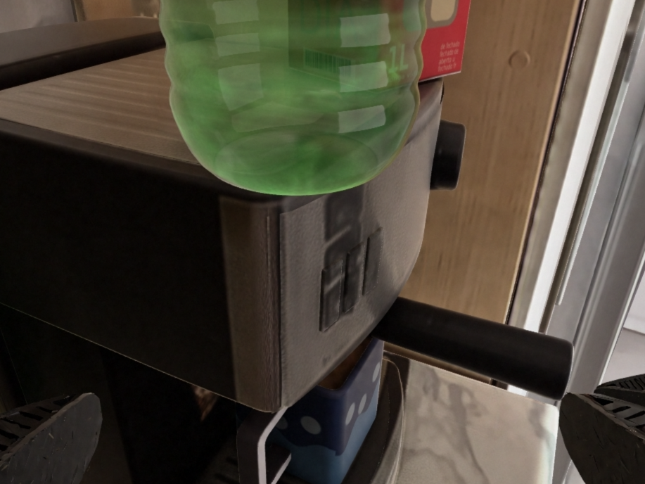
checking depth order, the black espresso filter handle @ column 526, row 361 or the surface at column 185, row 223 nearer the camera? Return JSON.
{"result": "surface at column 185, row 223"}
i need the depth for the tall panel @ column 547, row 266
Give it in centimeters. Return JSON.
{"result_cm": 48.6}
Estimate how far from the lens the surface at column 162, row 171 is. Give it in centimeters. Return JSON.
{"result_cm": 17.6}
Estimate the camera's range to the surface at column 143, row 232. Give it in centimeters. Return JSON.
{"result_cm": 19.2}
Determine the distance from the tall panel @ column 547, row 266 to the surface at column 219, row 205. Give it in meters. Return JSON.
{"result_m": 0.396}
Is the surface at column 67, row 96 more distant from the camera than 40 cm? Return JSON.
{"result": false}
